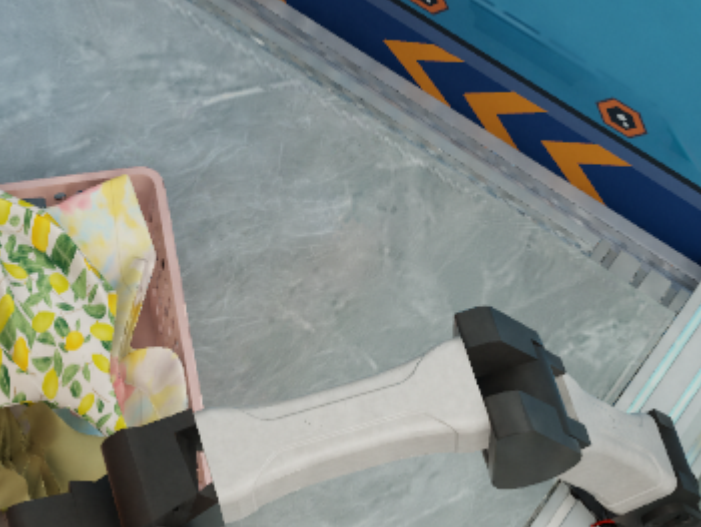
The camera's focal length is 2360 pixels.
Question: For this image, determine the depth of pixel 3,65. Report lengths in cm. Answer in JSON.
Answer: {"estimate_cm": 205}

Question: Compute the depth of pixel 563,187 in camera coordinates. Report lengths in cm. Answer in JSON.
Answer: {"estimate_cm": 209}

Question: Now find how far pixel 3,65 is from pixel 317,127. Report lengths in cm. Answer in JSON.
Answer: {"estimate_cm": 28}

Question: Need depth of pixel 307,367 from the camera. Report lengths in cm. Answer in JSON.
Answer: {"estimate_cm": 196}

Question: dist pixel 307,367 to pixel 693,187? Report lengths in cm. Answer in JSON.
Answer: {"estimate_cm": 36}

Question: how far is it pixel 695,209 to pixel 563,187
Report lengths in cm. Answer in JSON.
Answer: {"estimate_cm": 13}

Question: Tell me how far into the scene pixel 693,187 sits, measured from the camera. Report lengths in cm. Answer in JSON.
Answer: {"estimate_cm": 199}

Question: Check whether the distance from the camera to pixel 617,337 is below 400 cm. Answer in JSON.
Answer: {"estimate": true}

